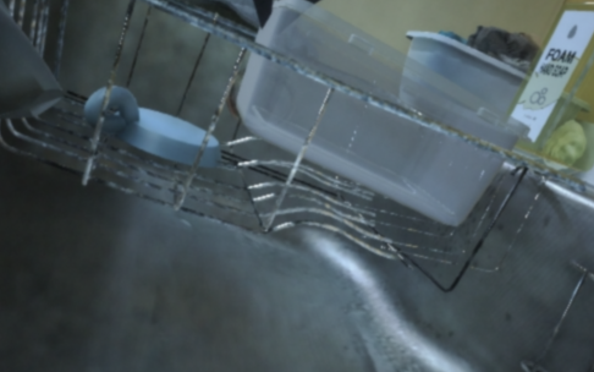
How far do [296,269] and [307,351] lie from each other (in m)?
0.143

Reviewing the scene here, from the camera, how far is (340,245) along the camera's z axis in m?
0.603

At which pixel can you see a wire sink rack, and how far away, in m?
(247, 44), 0.270 m

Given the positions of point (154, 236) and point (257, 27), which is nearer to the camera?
point (154, 236)

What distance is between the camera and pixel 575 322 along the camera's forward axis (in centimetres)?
37.5

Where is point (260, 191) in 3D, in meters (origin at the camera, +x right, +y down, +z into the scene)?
(-0.038, 0.006, 0.601)

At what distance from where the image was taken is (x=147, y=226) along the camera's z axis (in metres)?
0.501

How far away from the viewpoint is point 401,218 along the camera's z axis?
22.13 inches

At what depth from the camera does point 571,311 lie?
1.238 feet

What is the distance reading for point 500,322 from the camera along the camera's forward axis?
41.2cm

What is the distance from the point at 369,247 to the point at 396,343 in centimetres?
15.9

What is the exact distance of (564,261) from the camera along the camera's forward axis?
38.4 cm

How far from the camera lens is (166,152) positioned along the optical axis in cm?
36.3

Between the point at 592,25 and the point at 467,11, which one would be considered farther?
the point at 467,11

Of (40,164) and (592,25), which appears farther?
(40,164)

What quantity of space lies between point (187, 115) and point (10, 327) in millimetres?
307

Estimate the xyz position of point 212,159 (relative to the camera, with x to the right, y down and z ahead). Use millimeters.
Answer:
(-58, -18, 386)

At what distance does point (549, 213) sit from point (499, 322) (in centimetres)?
8.8
